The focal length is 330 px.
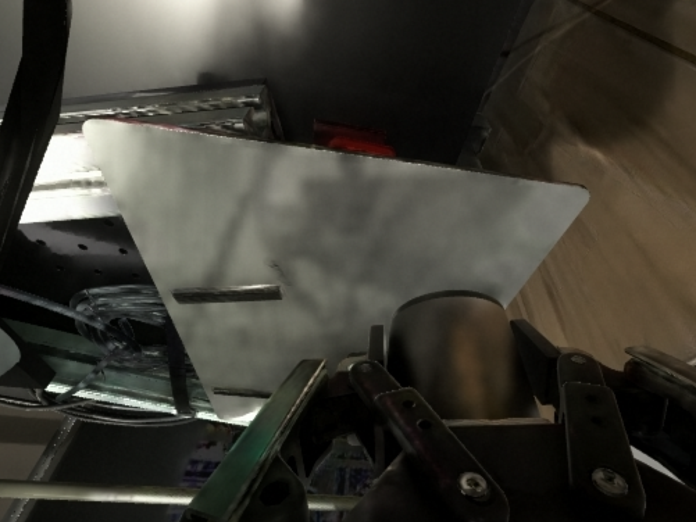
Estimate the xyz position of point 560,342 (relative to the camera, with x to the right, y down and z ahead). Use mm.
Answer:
(365, 140, 537)

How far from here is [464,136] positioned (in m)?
0.18

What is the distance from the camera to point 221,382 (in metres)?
0.27

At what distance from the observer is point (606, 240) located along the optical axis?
0.48 metres

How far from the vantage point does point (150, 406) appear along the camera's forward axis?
338 mm

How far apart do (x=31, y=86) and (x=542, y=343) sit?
0.510 feet

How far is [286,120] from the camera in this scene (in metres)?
0.18

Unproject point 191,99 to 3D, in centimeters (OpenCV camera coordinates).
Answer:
(-6.7, -7.0, 15.3)

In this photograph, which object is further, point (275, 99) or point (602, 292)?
point (602, 292)

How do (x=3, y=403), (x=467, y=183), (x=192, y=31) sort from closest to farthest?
1. (x=467, y=183)
2. (x=192, y=31)
3. (x=3, y=403)

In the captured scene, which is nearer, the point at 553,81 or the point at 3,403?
the point at 3,403

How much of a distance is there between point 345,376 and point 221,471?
0.06 meters

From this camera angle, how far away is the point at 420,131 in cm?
17.9

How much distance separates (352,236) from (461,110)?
0.289ft

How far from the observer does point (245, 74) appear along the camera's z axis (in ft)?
0.55

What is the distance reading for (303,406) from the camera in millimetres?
94

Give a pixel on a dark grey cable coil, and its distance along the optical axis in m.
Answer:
[132,295], 0.264 m

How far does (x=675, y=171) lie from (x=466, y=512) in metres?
0.55
